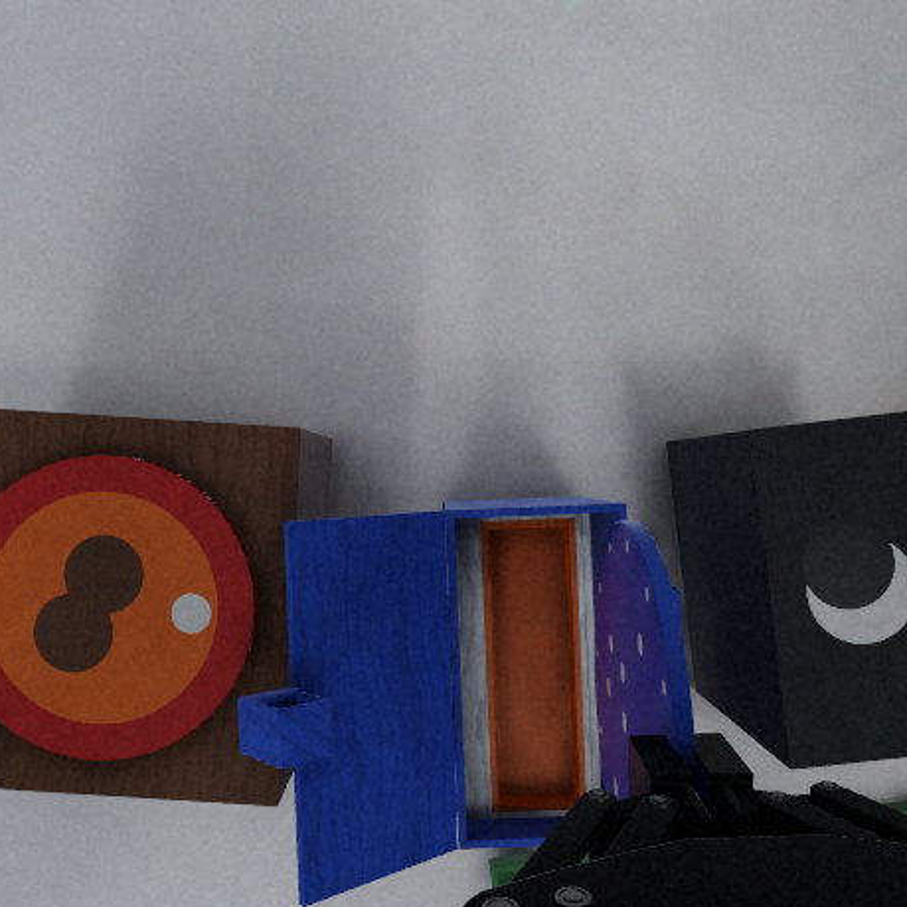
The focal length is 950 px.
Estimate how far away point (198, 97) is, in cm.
38.1
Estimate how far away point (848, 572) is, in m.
0.28
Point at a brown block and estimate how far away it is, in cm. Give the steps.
Position in the image: (246, 457)
Edge pixels: (110, 796), (134, 417)
Span in pixels = sqrt((134 - 110)^2 + (796 - 417)^2) = 380 px
True span ≈ 11.6 cm
Distance from the camera = focal length * true span / span in pixels = 950 * 11.6 / 380 = 29.0 cm
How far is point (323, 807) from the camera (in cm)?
25.2
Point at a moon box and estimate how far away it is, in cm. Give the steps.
Position in the image: (795, 635)
Edge pixels: (826, 421), (866, 760)
Span in pixels = sqrt((866 - 826)^2 + (760 - 421)^2) = 341 px
True span ≈ 10.0 cm
Distance from the camera = focal length * true span / span in pixels = 950 * 10.0 / 341 = 27.9 cm
